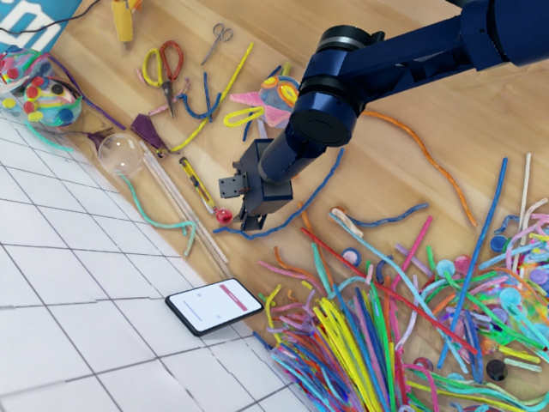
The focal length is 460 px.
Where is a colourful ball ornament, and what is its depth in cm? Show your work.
Location: (51, 100)
Endpoints: (51, 125), (54, 77)
Size in the image = √((54 - 51)² + (125 - 77)²) = 48 px
Real size ≈ 9.9 cm
Distance from the camera = focal length × real size / size in the image = 460 × 9.9 / 48 = 94.9 cm
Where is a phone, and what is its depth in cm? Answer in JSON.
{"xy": [237, 305], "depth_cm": 71.8}
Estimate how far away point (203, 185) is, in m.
0.835
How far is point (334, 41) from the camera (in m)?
0.436
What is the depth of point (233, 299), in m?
0.727
